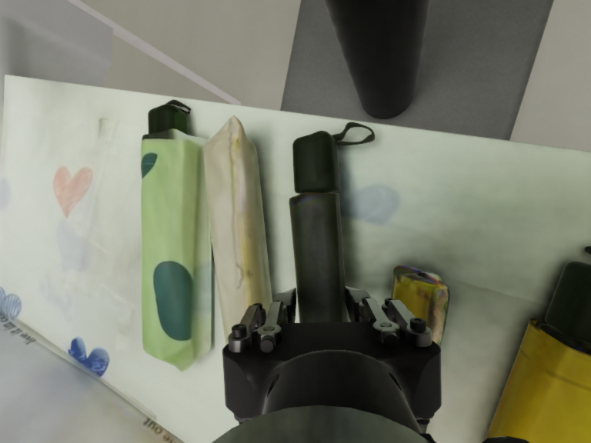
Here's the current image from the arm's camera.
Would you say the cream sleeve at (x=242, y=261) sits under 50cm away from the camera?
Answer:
yes
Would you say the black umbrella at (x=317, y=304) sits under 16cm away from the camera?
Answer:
no
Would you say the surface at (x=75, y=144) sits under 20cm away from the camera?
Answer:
no
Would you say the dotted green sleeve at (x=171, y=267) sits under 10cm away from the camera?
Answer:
no
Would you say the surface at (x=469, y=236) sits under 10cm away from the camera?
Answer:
no
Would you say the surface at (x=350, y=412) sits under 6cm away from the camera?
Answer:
yes
